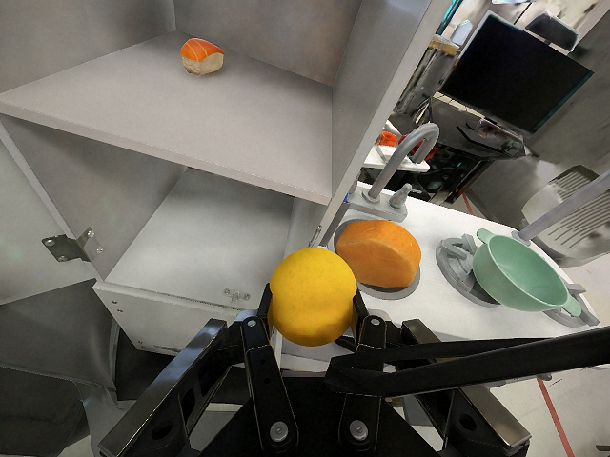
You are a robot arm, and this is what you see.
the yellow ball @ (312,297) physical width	50 millimeters.
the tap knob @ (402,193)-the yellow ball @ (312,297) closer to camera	The yellow ball.
